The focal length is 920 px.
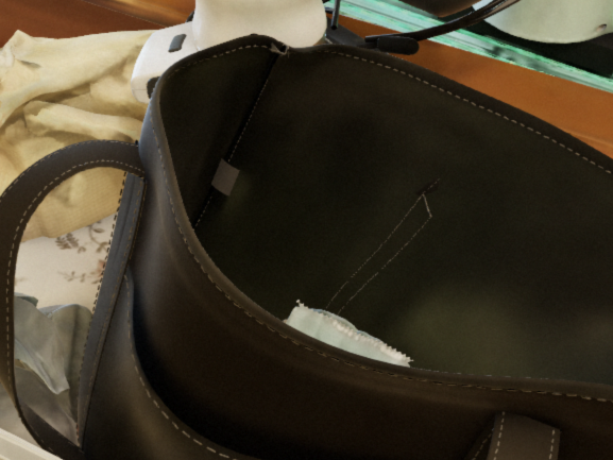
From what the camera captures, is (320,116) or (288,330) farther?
(320,116)

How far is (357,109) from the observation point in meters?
0.58

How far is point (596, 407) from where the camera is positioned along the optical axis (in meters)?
0.35

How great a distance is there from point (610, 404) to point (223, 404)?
163mm

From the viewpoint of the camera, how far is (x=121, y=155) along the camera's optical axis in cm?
43.5

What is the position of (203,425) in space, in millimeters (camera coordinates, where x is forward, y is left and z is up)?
(434, 49, -92)

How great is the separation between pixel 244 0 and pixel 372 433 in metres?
0.28

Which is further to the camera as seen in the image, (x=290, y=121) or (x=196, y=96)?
(x=290, y=121)

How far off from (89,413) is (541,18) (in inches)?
20.17

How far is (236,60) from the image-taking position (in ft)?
1.68

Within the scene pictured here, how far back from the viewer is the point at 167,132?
0.50m

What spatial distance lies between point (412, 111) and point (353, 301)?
0.515ft

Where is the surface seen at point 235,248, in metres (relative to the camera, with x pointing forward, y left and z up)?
(0.652, 0.051, -0.013)

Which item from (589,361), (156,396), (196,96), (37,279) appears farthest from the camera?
(37,279)

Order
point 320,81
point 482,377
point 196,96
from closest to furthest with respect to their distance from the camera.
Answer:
point 482,377 < point 196,96 < point 320,81

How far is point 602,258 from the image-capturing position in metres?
0.58

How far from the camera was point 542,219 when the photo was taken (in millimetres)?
589

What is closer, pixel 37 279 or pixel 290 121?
pixel 290 121

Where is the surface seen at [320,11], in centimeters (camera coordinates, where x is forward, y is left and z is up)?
(58.3, -0.9, 14.0)

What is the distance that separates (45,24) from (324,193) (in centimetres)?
43.5

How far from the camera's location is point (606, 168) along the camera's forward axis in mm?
559

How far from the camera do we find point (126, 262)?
18.12 inches

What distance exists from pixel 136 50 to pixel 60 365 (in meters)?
0.25
